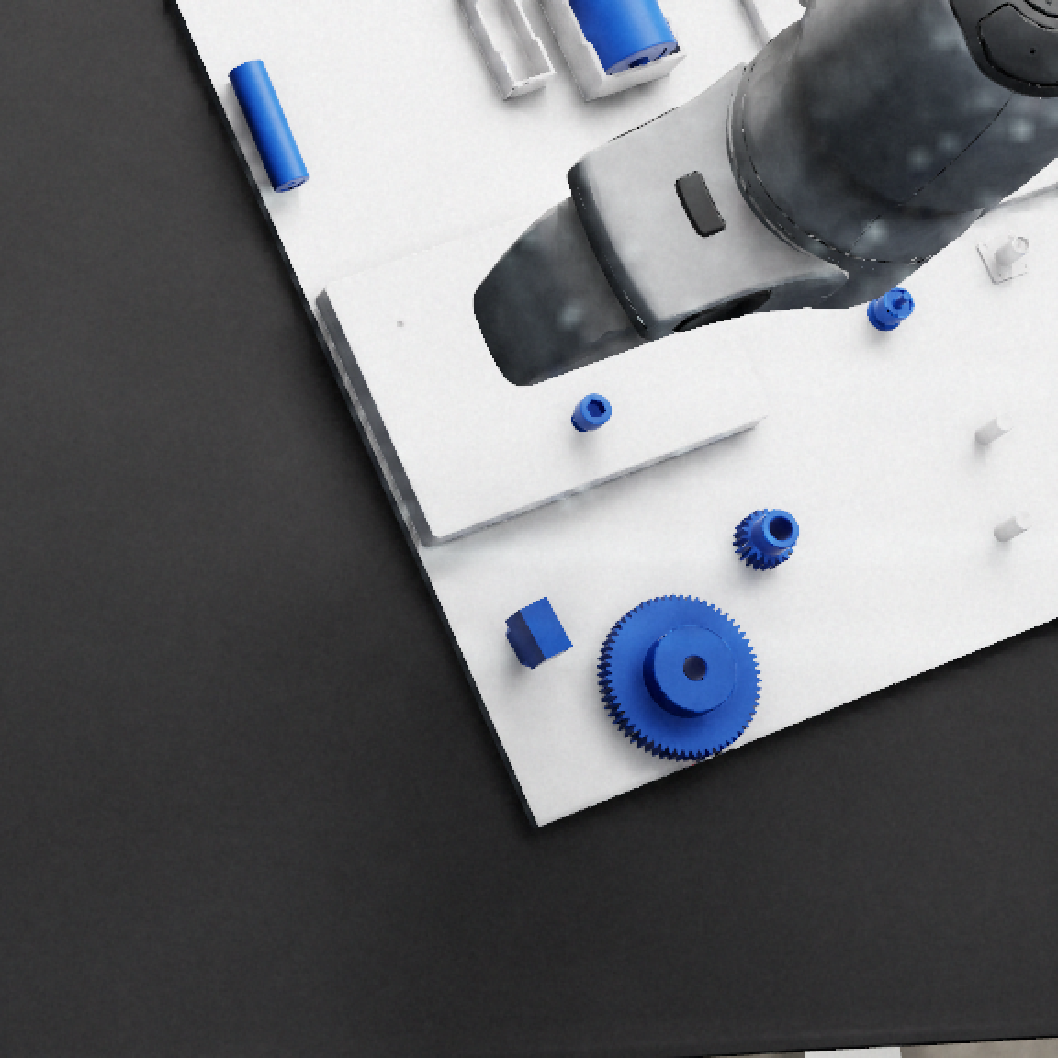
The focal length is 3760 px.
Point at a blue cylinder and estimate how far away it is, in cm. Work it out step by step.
Position in the image: (243, 76)
Endpoints: (243, 62), (294, 188)
Size in pixels = sqrt((294 - 243)**2 + (188 - 62)**2) = 136 px
Actual size ~ 5.2 cm
Distance = focal length * actual size / size in pixels = 3760 * 5.2 / 136 = 143.8 cm
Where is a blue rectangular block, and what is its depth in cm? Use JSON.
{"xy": [535, 643], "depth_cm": 137.7}
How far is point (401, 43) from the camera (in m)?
1.46
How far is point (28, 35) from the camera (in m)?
1.43
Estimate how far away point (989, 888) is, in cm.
142.9
